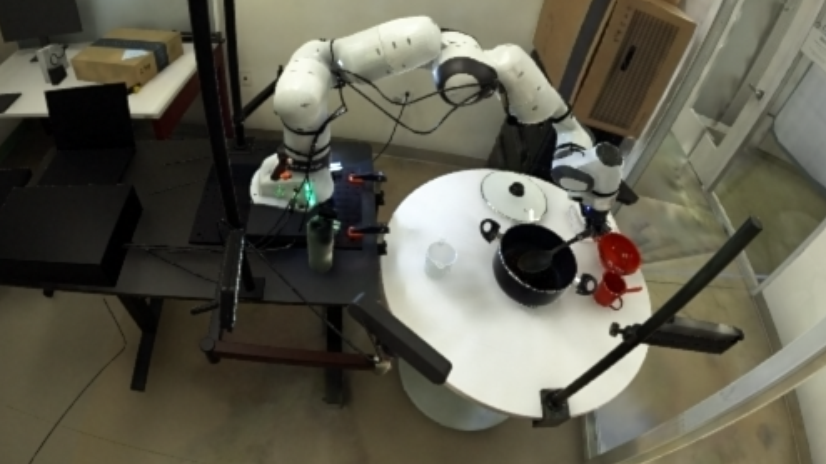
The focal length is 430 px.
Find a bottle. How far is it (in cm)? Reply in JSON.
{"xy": [316, 231], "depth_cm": 93.5}
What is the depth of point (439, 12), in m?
1.889
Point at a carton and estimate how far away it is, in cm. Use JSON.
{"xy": [591, 15], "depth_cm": 125.1}
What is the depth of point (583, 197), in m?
1.023
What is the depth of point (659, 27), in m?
1.111
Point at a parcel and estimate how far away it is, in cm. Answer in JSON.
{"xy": [144, 55], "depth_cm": 163.4}
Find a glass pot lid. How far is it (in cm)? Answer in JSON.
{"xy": [511, 194], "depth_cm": 142.3}
